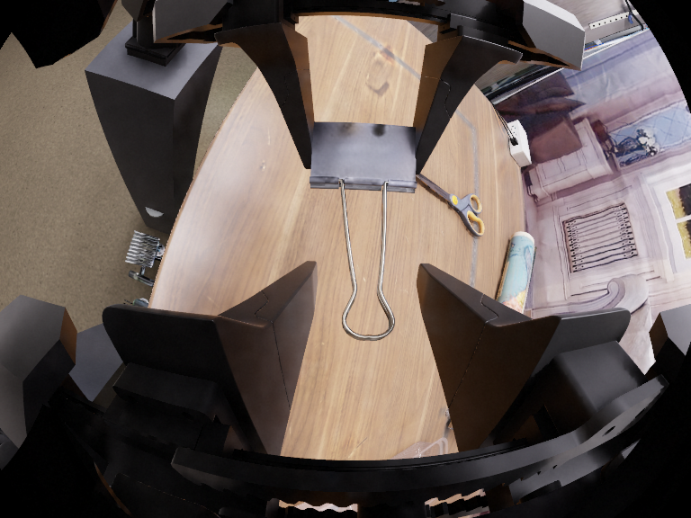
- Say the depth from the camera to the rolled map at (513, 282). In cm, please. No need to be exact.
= 49
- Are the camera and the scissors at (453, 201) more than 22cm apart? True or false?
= True
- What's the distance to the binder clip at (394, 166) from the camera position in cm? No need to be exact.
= 13
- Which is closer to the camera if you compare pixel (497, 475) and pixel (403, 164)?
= pixel (497, 475)
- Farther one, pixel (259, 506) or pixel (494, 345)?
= pixel (494, 345)
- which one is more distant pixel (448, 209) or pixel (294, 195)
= pixel (448, 209)
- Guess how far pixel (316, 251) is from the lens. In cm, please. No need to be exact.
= 31
